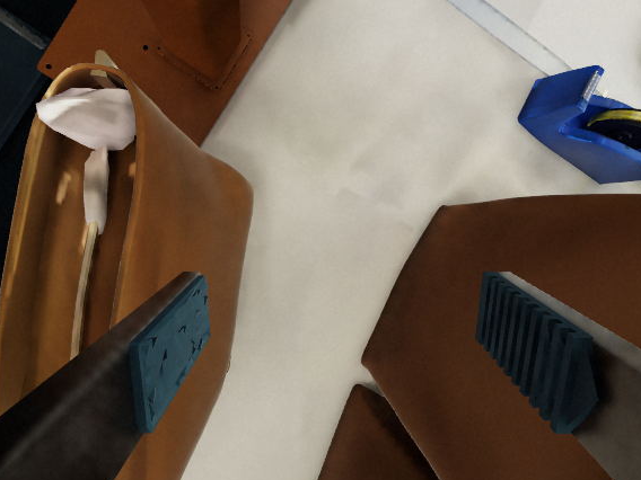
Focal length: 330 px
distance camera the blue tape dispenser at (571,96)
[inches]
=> approx. 16.8 in
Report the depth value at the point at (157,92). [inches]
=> approx. 33.1 in
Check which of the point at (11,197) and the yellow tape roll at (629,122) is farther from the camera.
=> the point at (11,197)
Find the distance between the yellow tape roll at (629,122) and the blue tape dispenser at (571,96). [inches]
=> approx. 3.2 in
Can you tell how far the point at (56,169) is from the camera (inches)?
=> approx. 6.1 in
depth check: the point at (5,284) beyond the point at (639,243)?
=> no
